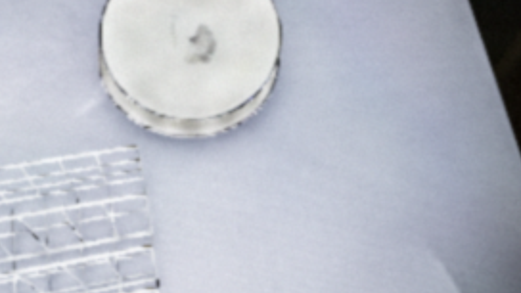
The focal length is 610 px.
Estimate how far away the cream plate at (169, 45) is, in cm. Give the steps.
Real span ≈ 17.8 cm
Edges: (100, 36), (281, 36)
Apparent span = 281 − 100 = 181 px
Distance = focal length × real span ÷ apparent span = 610 × 17.8 ÷ 181 = 60.0 cm
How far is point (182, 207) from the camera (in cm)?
56.2
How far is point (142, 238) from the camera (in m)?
0.544
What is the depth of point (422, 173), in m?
0.608
